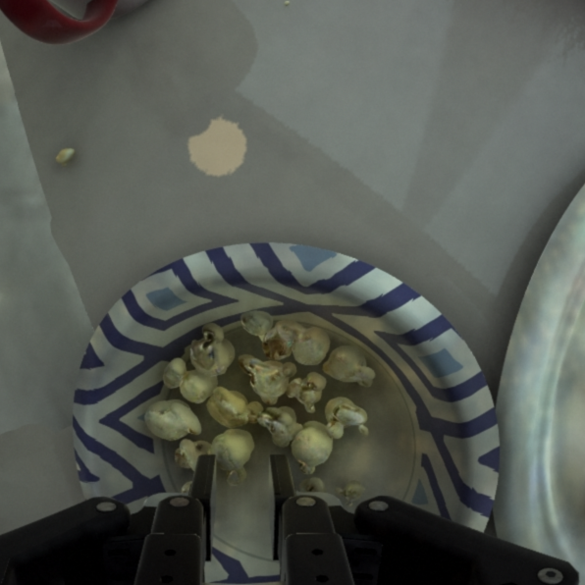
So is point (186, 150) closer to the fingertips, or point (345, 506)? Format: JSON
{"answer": "point (345, 506)"}
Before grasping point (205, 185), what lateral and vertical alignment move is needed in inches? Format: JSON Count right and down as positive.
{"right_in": -0.6, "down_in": -4.3}
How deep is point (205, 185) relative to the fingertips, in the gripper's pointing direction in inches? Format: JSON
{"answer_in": 1.0}
